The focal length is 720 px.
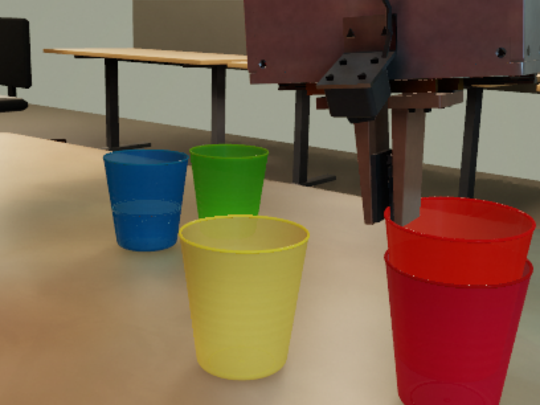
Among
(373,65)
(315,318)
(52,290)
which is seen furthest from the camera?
(52,290)

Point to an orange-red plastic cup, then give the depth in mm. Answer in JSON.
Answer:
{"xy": [478, 230], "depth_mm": 398}

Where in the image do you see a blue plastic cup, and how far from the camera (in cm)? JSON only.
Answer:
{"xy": [154, 221], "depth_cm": 62.5}

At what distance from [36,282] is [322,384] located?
259mm

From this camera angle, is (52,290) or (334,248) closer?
(52,290)

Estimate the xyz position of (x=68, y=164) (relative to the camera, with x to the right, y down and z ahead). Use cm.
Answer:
(-28.1, -5.3, 101.1)

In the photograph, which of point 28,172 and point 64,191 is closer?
point 64,191

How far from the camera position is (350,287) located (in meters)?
0.56

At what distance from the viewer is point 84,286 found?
0.55 metres

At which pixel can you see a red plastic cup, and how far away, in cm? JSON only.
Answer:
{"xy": [438, 336], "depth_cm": 35.1}

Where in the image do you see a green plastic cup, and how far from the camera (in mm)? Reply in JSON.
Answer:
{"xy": [229, 176], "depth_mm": 652}

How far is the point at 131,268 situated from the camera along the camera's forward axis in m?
0.60

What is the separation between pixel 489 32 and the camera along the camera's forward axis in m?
0.32

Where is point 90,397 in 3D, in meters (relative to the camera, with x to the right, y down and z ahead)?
(-0.096, 0.104, 0.391)

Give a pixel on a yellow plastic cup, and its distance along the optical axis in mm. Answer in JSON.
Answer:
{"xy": [240, 298], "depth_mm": 390}

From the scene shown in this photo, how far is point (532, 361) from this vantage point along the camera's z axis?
44.4cm

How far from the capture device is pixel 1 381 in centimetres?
40.6

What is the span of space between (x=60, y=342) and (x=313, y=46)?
0.802ft

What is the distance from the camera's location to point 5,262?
1.972 feet

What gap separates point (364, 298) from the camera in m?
0.54

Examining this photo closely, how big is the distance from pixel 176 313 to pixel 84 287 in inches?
3.45

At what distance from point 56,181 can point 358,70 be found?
651mm
